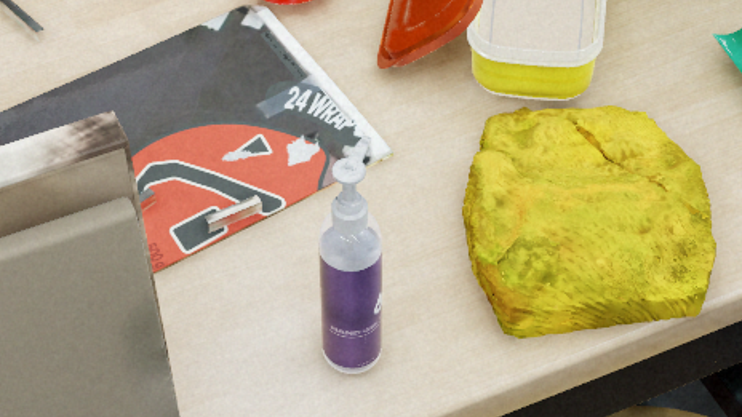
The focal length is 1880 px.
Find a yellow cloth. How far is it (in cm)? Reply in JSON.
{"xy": [594, 189], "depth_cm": 147.8}
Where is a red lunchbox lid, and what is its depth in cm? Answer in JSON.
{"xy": [430, 11], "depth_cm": 161.8}
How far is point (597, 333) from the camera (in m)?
1.426
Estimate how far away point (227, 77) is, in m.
1.646
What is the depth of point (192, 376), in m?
1.427
